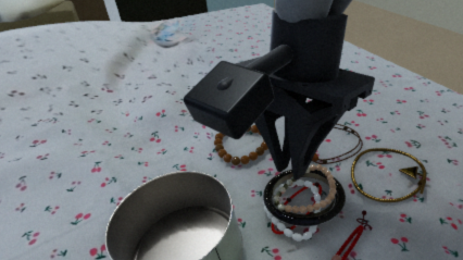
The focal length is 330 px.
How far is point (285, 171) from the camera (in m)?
0.355
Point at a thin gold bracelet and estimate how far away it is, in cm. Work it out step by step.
Pixel: (421, 183)
Endpoints: (351, 175), (426, 175)
Apparent span = 426 − 351 = 75 px
Actual span ≈ 7.2 cm
Distance from the camera = focal length × actual span / apparent span = 330 × 7.2 / 75 = 31.7 cm
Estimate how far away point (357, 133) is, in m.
0.397
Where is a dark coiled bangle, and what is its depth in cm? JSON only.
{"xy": [304, 221], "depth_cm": 29.4}
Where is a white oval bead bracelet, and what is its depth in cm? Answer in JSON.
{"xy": [295, 235], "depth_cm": 29.2}
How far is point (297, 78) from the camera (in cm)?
24.9
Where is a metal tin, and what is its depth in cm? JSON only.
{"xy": [177, 220], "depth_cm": 31.9}
